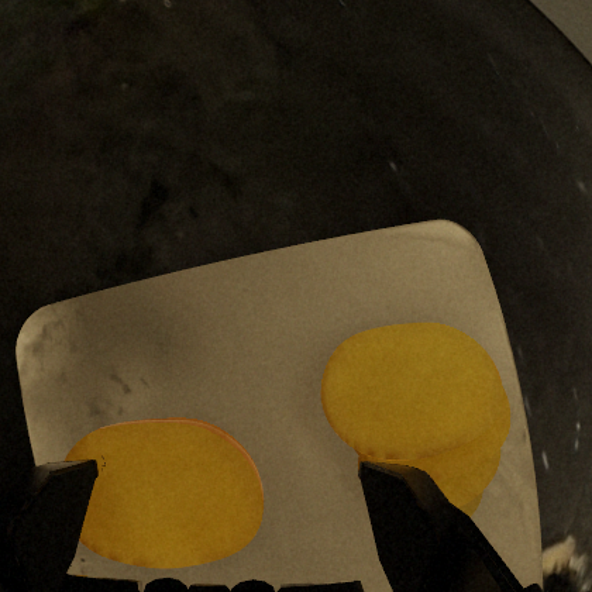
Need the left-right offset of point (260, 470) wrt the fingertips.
right by 1.1 cm
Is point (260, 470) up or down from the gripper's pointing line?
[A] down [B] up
A
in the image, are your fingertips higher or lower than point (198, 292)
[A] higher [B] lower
B
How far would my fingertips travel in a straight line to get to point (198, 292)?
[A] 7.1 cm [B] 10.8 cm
A
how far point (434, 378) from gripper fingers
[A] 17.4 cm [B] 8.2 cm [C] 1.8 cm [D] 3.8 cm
B
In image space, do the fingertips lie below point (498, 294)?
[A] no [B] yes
B
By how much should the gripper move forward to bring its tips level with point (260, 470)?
2.7 cm
